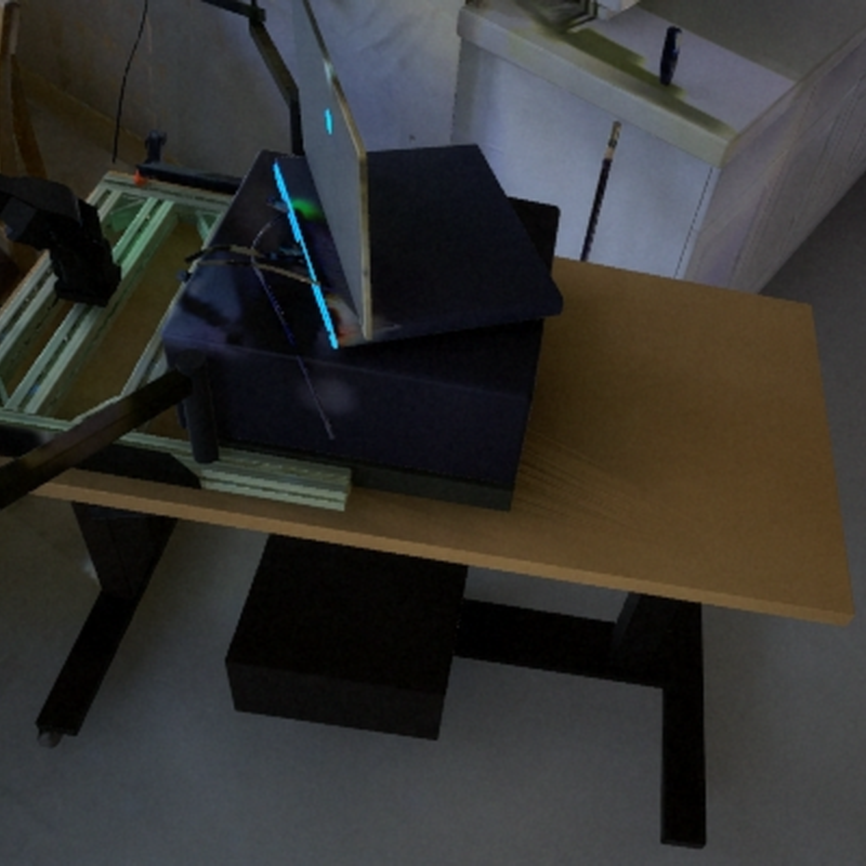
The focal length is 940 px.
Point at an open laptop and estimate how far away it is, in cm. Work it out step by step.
Position in the image: (434, 221)
Opposite edges: (294, 44), (453, 331)
Size in the image = sqrt((453 - 294)^2 + (331 - 44)^2) = 328 px
Real size: about 37.6 cm
Distance = focal length * real size / size in the image = 940 * 37.6 / 328 = 107.8 cm
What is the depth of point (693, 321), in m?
1.503
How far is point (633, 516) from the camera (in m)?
1.226
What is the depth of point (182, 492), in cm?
113.1
